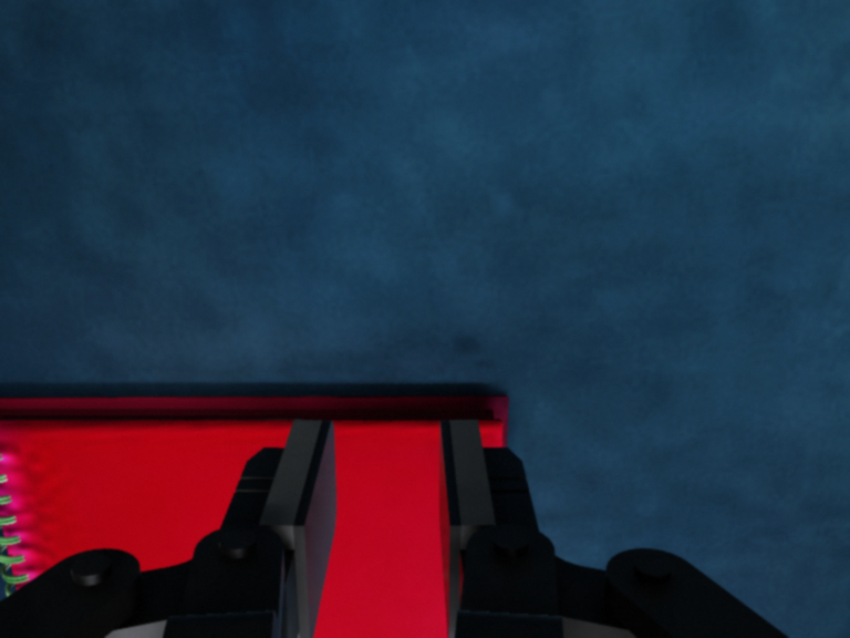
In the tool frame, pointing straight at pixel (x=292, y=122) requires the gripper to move up.
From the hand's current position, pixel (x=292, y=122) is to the left.
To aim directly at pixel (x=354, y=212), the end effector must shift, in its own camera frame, up.
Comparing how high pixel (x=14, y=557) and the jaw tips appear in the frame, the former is lower.
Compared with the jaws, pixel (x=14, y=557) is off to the left.
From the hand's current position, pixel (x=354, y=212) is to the left.
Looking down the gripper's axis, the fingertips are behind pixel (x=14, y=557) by 133mm.
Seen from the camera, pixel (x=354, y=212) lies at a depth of 293mm.
